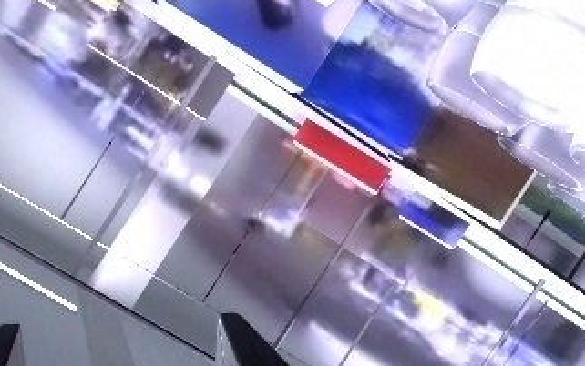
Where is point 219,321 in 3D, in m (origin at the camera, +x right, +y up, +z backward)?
(-0.011, -0.020, -0.111)

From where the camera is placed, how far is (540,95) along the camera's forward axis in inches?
26.40

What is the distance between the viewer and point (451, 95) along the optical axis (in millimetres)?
821

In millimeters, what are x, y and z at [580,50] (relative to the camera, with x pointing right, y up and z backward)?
(204, 98, -597)

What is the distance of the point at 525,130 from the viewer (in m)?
0.798

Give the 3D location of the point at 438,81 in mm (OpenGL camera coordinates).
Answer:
(134, 97, -757)

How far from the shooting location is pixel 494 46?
0.623 meters

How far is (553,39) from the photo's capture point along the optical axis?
59.9 centimetres

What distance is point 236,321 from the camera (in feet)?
0.356

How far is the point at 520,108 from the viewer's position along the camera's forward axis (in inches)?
27.25

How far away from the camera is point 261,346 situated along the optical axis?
0.100m

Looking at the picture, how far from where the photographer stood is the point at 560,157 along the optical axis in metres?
0.785
